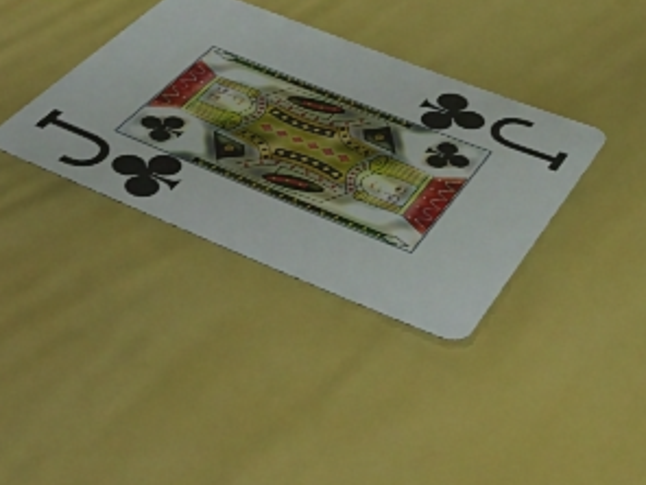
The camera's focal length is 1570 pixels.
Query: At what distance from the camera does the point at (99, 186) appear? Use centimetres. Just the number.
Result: 25.4
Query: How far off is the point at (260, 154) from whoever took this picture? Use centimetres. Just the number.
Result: 26.4
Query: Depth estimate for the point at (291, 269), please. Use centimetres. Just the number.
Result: 24.3
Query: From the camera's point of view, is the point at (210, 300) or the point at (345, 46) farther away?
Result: point at (345, 46)
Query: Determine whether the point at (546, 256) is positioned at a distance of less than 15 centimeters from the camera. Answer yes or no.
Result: No.
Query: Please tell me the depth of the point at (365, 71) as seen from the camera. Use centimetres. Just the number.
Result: 28.6
